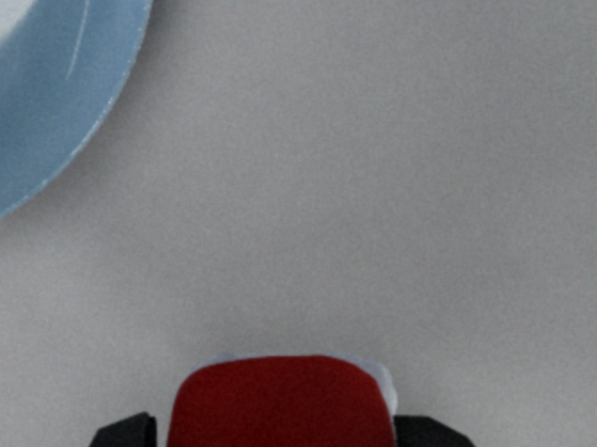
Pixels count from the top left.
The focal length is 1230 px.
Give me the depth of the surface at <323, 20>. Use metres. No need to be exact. ~0.17 m
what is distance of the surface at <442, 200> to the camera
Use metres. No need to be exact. ~0.18 m
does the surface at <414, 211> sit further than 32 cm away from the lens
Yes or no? no
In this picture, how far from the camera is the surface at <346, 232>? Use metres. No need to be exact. ~0.18 m
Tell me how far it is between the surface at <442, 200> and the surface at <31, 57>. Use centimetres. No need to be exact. ~6 cm
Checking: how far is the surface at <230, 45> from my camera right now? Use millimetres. ~167 mm
